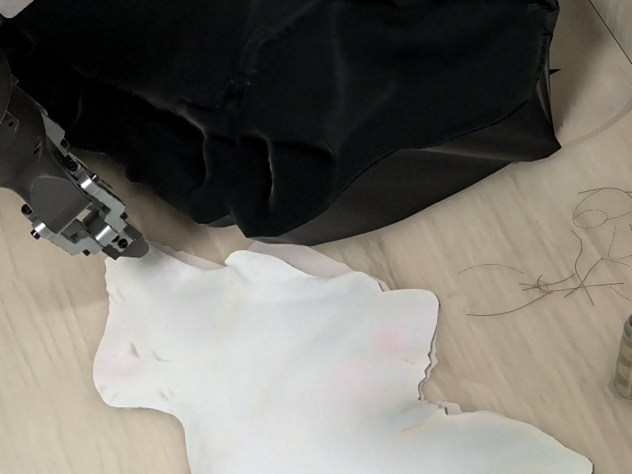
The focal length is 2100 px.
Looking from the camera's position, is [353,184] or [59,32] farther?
[59,32]

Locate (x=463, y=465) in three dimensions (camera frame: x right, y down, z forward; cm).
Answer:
(7.5, 11.6, 107.1)

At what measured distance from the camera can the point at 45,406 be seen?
1102 mm

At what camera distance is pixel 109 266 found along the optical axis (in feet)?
3.771

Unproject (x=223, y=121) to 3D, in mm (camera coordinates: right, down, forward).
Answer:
(-50, -62, 1127)

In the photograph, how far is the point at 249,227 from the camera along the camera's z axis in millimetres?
1133

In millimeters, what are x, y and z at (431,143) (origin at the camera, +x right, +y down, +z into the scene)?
(61, -49, 1111)

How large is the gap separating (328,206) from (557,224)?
0.141 metres

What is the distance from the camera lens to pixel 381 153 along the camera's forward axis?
1.101 meters

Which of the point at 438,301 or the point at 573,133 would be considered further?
the point at 573,133

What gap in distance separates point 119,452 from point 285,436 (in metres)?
0.086

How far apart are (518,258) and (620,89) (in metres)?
0.138

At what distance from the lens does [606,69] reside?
123.6 centimetres

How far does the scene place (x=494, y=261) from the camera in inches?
45.48

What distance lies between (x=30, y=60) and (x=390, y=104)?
0.702ft

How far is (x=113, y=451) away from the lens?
1086 millimetres

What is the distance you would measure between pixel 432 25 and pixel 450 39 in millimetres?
13

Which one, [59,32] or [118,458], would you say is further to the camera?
[59,32]

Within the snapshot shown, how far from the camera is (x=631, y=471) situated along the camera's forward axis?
1.077 meters

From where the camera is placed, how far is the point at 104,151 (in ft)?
3.889

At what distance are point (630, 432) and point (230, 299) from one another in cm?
22.5
